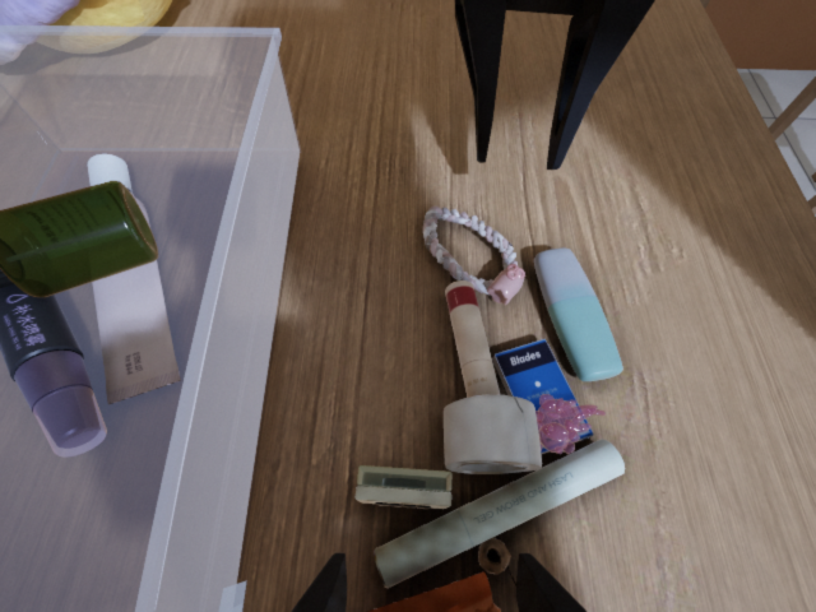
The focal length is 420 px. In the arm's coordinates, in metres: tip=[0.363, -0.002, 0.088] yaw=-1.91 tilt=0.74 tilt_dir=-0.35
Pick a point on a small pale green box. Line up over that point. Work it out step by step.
Small pale green box: at (412, 486)
Going straight down, the gripper lands at: (422, 558)
Gap right in the image: about -0.004 m
Gap up in the image: about 0.025 m
Image right, in the arm's axes = (cos(yaw), sin(yaw)) = (cos(-1.91), sin(-1.91)) = (-0.333, -0.943)
Image up, in the arm's axes = (-sin(yaw), cos(yaw)) = (0.943, -0.333)
Move = gap right * image right + gap up * image up = -0.004 * (-0.333, -0.943) + 0.025 * (0.943, -0.333) = (0.025, -0.005) m
Target = tip + move = (0.363, -0.002) + (0.025, -0.005) = (0.388, -0.007) m
Distance to move = sqrt(0.025^2 + (-0.005)^2) = 0.025 m
Lined up before moving (within 0.02 m)? 0.025 >= 0.02, so no
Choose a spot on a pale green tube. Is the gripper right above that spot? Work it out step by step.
Pale green tube: at (404, 551)
Going straight down, the gripper lands at: (422, 558)
Gap right in the image: about -0.007 m
Gap up in the image: about 0.003 m
Image right, in the arm's axes = (cos(yaw), sin(yaw)) = (cos(-1.91), sin(-1.91)) = (-0.333, -0.943)
Image up, in the arm's axes = (-sin(yaw), cos(yaw)) = (0.943, -0.333)
Move = gap right * image right + gap up * image up = -0.007 * (-0.333, -0.943) + 0.003 * (0.943, -0.333) = (0.005, 0.006) m
Target = tip + move = (0.363, -0.002) + (0.005, 0.006) = (0.368, 0.004) m
Distance to move = sqrt(0.005^2 + 0.006^2) = 0.008 m
Lined up (within 0.02 m)? 0.008 < 0.02, so yes
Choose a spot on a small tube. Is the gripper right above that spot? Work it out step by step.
Small tube: at (476, 376)
Going straight down, the gripper lands at: (422, 558)
Gap right in the image: about 0.026 m
Gap up in the image: about 0.072 m
Image right, in the arm's axes = (cos(yaw), sin(yaw)) = (cos(-1.91), sin(-1.91)) = (-0.333, -0.943)
Image up, in the arm's axes = (-sin(yaw), cos(yaw)) = (0.943, -0.333)
Move = gap right * image right + gap up * image up = 0.026 * (-0.333, -0.943) + 0.072 * (0.943, -0.333) = (0.059, -0.048) m
Target = tip + move = (0.363, -0.002) + (0.059, -0.048) = (0.422, -0.050) m
Distance to move = sqrt(0.059^2 + (-0.048)^2) = 0.076 m
Lined up (within 0.02 m)? 0.076 >= 0.02, so no
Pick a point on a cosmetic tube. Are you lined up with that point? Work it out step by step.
Cosmetic tube: at (123, 315)
Going straight down, the gripper lands at: (422, 558)
Gap right in the image: about -0.151 m
Gap up in the image: about 0.108 m
Image right, in the arm's axes = (cos(yaw), sin(yaw)) = (cos(-1.91), sin(-1.91)) = (-0.333, -0.943)
Image up, in the arm's axes = (-sin(yaw), cos(yaw)) = (0.943, -0.333)
Move = gap right * image right + gap up * image up = -0.151 * (-0.333, -0.943) + 0.108 * (0.943, -0.333) = (0.152, 0.106) m
Target = tip + move = (0.363, -0.002) + (0.152, 0.106) = (0.515, 0.104) m
Distance to move = sqrt(0.152^2 + 0.106^2) = 0.185 m
Lined up (within 0.02 m)? 0.185 >= 0.02, so no
